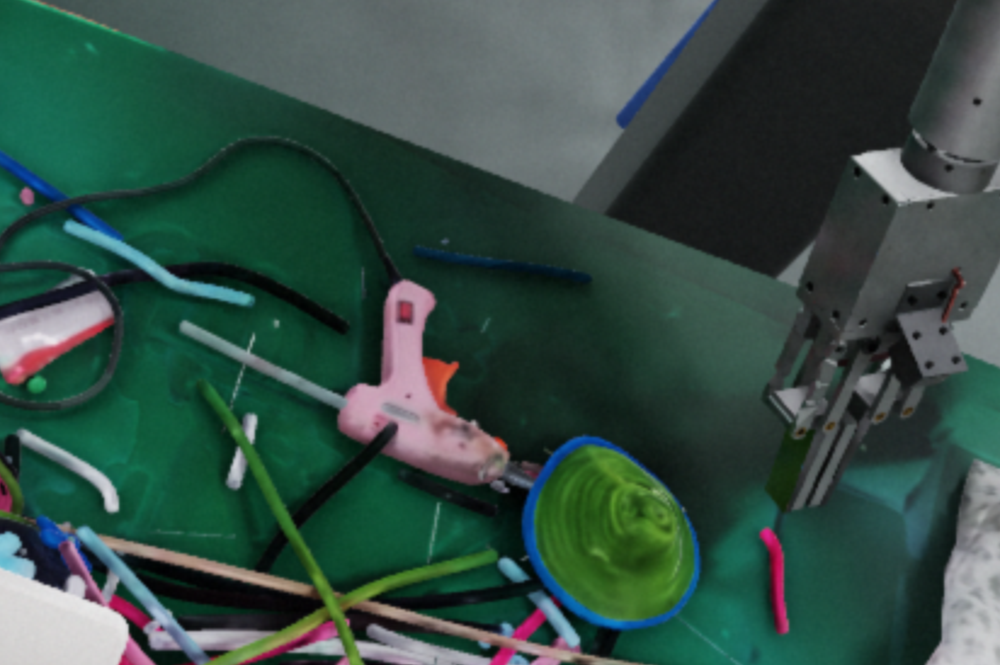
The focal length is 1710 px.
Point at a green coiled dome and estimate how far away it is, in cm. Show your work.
Position in the image: (608, 532)
Endpoints: (541, 473), (679, 611)
Span in pixels = √((679 - 541)² + (611 - 473)²) = 195 px
True span ≈ 11.5 cm
Depth = focal length · true span / span in pixels = 1710 · 11.5 / 195 = 100.8 cm
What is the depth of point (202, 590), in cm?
92.3
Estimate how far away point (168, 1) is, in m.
1.991
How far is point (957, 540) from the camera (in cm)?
104.3
